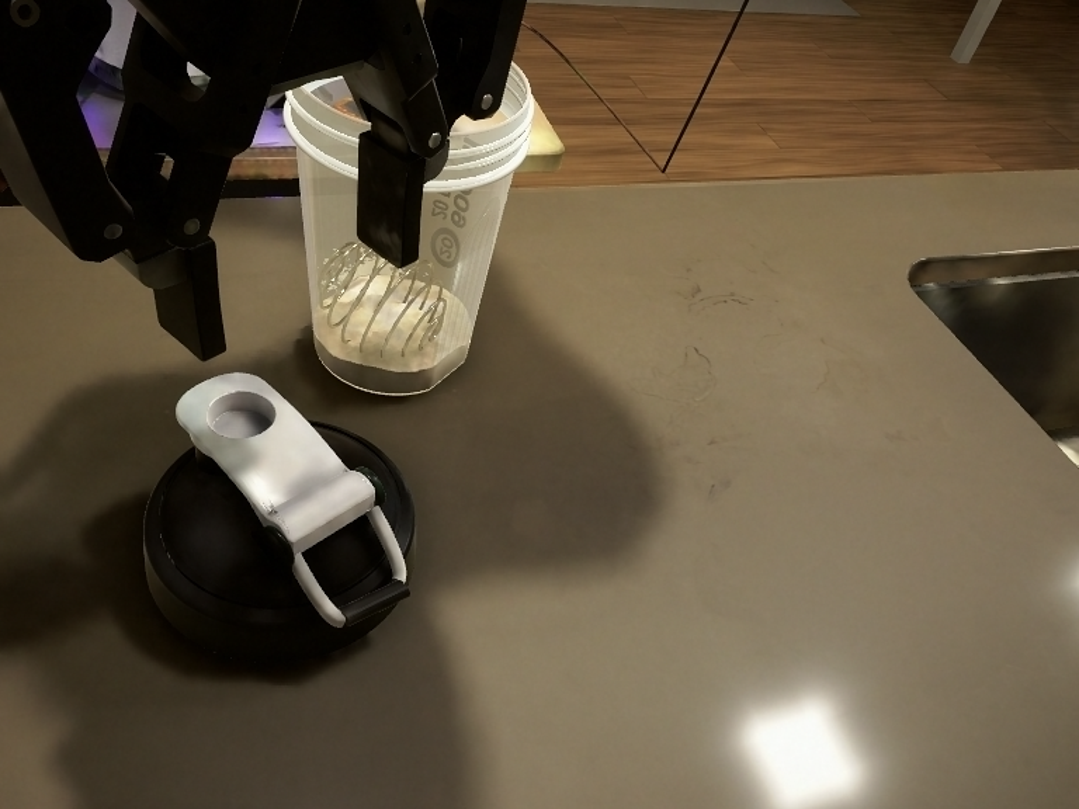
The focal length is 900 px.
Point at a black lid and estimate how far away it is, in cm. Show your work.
Location: (322, 530)
Edges: (153, 490), (414, 568)
Apparent size = sqrt((414 - 153)^2 + (568 - 490)^2) = 272 px
Physical size ≈ 9.5 cm
Depth = focal length * physical size / apparent size = 900 * 9.5 / 272 = 31.4 cm
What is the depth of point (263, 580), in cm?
29.2
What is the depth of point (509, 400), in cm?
40.9
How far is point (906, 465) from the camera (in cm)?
42.6
